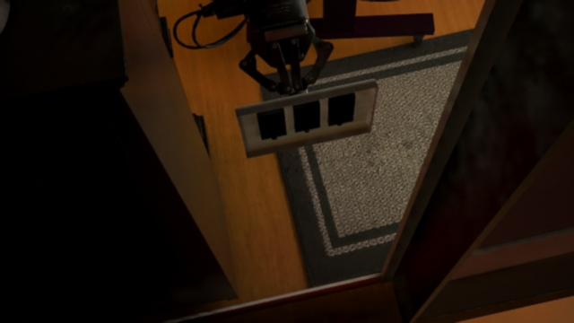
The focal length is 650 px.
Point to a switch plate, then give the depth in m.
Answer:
(291, 129), 0.860 m

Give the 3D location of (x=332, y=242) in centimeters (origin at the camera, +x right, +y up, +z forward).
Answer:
(13.7, -24.5, 195.7)

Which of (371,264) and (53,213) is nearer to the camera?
(53,213)

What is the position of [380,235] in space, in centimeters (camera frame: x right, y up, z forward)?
(28.3, -22.4, 195.8)

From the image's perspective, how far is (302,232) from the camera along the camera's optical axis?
1974 mm

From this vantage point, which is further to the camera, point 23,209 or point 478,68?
point 23,209

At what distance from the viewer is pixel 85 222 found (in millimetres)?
1107

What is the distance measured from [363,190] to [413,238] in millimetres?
565

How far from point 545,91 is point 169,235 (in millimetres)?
800

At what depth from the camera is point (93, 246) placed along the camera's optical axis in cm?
122.6

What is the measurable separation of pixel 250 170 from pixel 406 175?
49.4 cm

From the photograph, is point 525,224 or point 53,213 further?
point 525,224

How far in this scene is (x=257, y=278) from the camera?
1935 millimetres

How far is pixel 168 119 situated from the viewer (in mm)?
1108

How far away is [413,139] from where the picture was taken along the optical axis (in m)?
2.078

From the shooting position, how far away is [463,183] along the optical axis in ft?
3.315

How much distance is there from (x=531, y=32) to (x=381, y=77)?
151.2 centimetres

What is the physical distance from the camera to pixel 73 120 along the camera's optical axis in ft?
2.618
